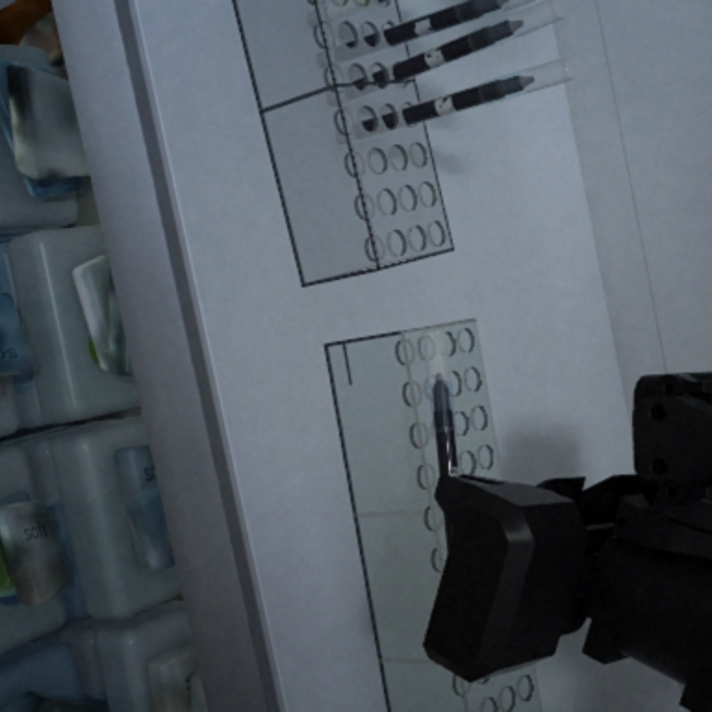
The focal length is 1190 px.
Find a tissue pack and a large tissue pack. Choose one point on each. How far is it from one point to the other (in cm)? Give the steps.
Tissue pack: at (39, 572), depth ≈ 92.4 cm
Large tissue pack: at (99, 518), depth ≈ 97.8 cm
Gap in the image plane ≈ 4.7 cm
Depth gap = 97.8 - 92.4 = 5.4 cm
Straight-line distance = sqrt(gap in the image plane^2 + depth gap^2) = sqrt(4.7^2 + 5.4^2) = 7.2 cm
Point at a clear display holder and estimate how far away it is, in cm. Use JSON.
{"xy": [310, 125], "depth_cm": 52.4}
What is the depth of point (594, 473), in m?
0.732
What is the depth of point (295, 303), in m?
0.544
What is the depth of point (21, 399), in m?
1.009
